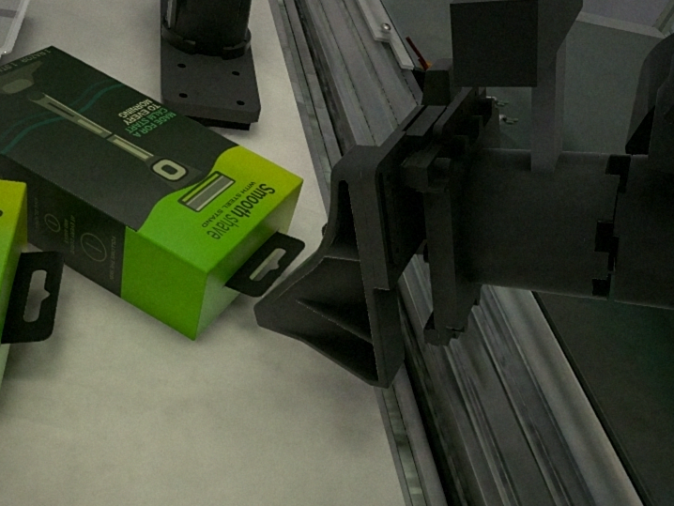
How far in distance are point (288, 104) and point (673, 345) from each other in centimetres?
33.0

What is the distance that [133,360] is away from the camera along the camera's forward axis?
1.036 ft

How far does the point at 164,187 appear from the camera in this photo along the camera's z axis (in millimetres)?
331

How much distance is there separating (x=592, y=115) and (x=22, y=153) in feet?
1.790

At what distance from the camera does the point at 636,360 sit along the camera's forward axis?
1.361 feet

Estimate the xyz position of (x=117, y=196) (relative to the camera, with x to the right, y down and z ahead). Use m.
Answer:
(-0.107, -0.027, 0.317)

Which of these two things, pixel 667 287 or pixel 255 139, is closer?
pixel 667 287

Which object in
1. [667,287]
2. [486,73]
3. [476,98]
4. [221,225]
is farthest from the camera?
[221,225]

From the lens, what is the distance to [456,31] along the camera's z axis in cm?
19.5

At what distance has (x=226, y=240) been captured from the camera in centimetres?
31.6

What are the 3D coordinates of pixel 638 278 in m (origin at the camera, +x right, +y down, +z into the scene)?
(0.106, 0.009, 0.231)

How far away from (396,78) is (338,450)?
40.4 cm

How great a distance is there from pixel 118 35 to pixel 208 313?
30.9 centimetres

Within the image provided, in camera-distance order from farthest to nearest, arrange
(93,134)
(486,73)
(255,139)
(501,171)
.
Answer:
(255,139) → (93,134) → (501,171) → (486,73)

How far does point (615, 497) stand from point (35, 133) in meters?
0.350

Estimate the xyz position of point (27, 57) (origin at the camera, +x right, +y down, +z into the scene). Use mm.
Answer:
(-181, -114, 380)

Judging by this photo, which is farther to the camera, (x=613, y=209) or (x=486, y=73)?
(x=613, y=209)

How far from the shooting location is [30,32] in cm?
49.8

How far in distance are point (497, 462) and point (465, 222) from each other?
156 millimetres

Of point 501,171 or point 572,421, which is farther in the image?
point 572,421

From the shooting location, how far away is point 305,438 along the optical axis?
31.1cm

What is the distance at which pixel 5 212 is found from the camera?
290mm

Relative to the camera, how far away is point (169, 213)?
0.319m
